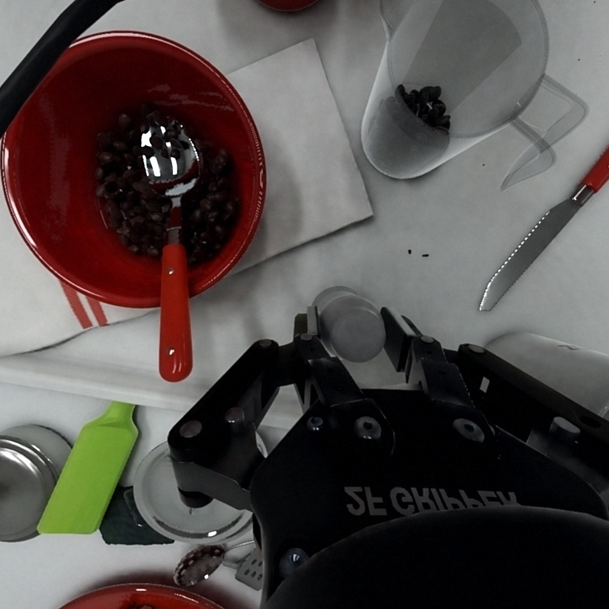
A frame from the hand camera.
Need the farther of the small grey shaker at (340, 334) and the red handled knife at (532, 246) from the camera.
the red handled knife
Need the farther of pixel (332, 511) and pixel (166, 379) from the camera.
pixel (166, 379)
Need the farther of pixel (472, 456) and the clear plastic measuring cup at (431, 37) from the camera.
the clear plastic measuring cup at (431, 37)
Need the farther of the red handled spoon at (176, 316) and pixel (563, 371) from the camera.
pixel (563, 371)
Need the farther of pixel (229, 476) and pixel (521, 285) from the camera.
pixel (521, 285)
the depth at pixel (429, 422)?
3.3 inches
